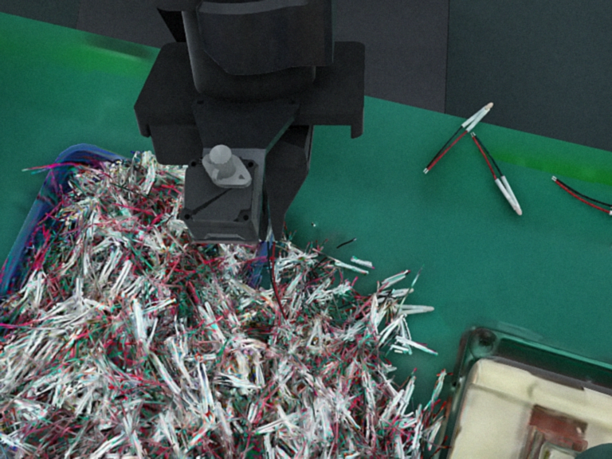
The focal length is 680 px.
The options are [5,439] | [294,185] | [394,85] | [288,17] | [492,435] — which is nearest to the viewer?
[288,17]

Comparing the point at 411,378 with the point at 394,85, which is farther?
the point at 394,85

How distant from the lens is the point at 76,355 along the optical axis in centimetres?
40.8

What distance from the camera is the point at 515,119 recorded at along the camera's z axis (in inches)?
49.03

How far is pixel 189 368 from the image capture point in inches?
16.03

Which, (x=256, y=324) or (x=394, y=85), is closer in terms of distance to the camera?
(x=256, y=324)

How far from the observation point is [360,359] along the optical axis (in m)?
0.419

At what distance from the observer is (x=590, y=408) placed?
0.376 metres

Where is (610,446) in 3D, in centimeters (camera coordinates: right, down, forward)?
(11.0, 7.8, 24.6)

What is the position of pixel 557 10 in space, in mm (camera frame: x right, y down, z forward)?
(475, -413, 1288)

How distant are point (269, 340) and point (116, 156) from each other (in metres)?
0.165

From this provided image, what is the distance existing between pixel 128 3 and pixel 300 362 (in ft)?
2.931

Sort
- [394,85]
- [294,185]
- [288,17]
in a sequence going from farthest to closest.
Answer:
[394,85] > [294,185] > [288,17]

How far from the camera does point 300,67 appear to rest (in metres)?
0.296

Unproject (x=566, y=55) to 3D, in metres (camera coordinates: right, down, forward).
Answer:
(0.482, -0.323, 1.264)

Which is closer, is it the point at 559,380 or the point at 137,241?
the point at 559,380

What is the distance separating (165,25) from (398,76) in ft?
1.268

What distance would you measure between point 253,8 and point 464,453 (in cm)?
25.7

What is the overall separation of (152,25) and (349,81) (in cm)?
88.1

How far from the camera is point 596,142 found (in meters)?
1.217

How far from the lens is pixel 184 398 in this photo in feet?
1.311

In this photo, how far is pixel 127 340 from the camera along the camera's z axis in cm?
40.8

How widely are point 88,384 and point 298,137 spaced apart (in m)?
0.205
